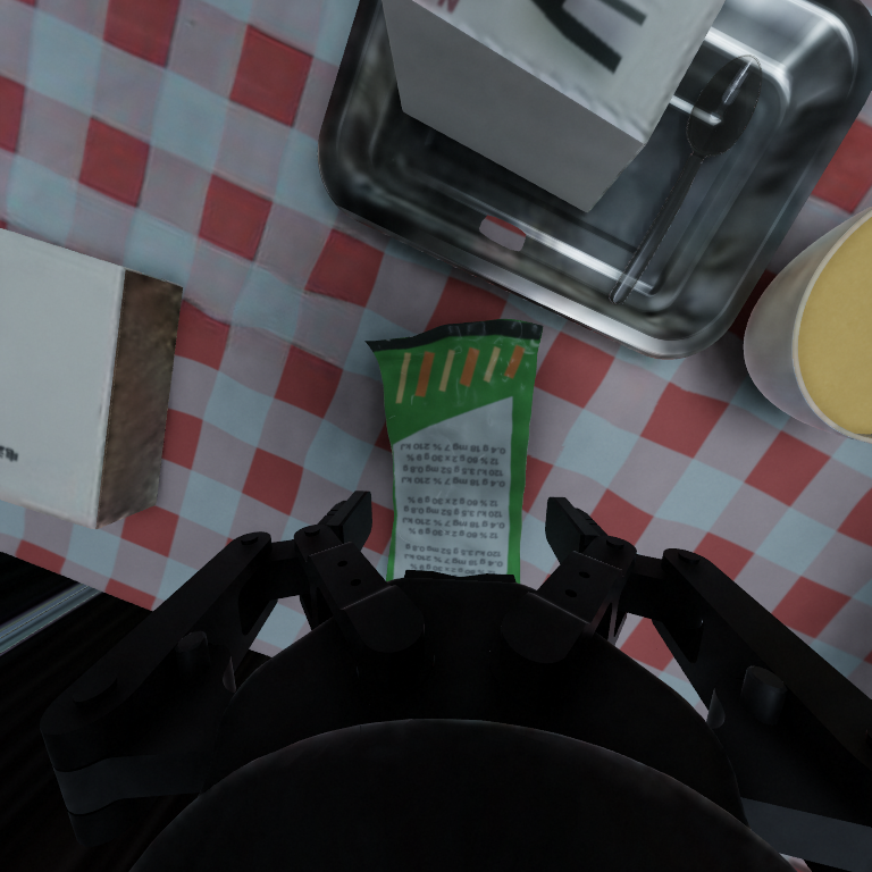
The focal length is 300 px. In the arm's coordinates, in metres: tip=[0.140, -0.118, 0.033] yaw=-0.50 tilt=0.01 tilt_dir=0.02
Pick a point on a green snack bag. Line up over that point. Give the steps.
Green snack bag: at (429, 385)
Going straight down, the gripper lands at: (456, 491)
Gap right in the picture ≈ -0.017 m
Gap up in the picture ≈ 0.060 m
Picture right, in the arm's axes = (cos(yaw), sin(yaw)) = (cos(-0.50), sin(-0.50)) = (0.878, -0.479)
Picture up, in the arm's axes = (-sin(yaw), cos(yaw)) = (0.479, 0.878)
Move = gap right · picture right + gap up · picture up = -0.017 · (0.878, -0.479) + 0.060 · (0.479, 0.878) = (0.014, 0.061) m
Target = tip + move = (0.140, -0.118) + (0.014, 0.061) = (0.154, -0.057) m
Length of the move = √(0.014² + 0.061²) = 0.063 m
Lined up before the move (within 0.02 m)? 0.063 ≥ 0.02, so no
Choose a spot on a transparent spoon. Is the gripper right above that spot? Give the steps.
Transparent spoon: at (727, 85)
Going straight down, the gripper lands at: (456, 491)
Gap right in the picture ≈ 0.140 m
Gap up in the picture ≈ 0.217 m
Picture right, in the arm's axes = (cos(yaw), sin(yaw)) = (cos(-0.50), sin(-0.50)) = (0.878, -0.479)
Picture up, in the arm's axes = (-sin(yaw), cos(yaw)) = (0.479, 0.878)
Move = gap right · picture right + gap up · picture up = 0.140 · (0.878, -0.479) + 0.217 · (0.479, 0.878) = (0.227, 0.123) m
Target = tip + move = (0.140, -0.118) + (0.227, 0.123) = (0.367, 0.005) m
Length of the move = √(0.227² + 0.123²) = 0.258 m
Lined up (within 0.02 m)? 0.258 ≥ 0.02, so no
